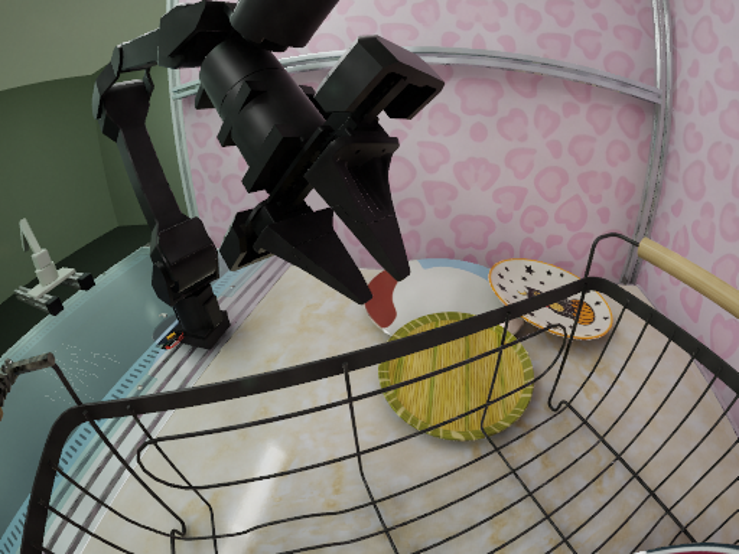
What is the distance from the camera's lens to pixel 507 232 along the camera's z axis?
1.956 ft

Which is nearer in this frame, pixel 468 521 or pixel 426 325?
pixel 468 521

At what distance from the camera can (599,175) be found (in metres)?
0.493

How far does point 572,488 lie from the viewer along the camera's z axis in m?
0.208

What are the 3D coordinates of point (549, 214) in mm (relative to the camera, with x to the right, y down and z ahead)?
(354, -124, 557)

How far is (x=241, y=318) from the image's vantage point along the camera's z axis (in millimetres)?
471

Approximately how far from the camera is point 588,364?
34.3 cm

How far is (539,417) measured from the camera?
0.287m

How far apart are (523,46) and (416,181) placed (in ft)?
1.098

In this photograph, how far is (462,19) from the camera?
0.422 meters

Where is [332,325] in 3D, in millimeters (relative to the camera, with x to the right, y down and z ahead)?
(-52, 69, 451)

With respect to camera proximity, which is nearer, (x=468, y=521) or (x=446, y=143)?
(x=468, y=521)

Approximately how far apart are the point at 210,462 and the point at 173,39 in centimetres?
37.0

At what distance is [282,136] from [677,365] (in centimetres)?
55.6

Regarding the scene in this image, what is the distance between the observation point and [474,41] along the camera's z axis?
1.437ft

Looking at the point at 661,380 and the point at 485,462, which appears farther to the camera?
the point at 661,380

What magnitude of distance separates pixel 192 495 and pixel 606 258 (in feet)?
2.623
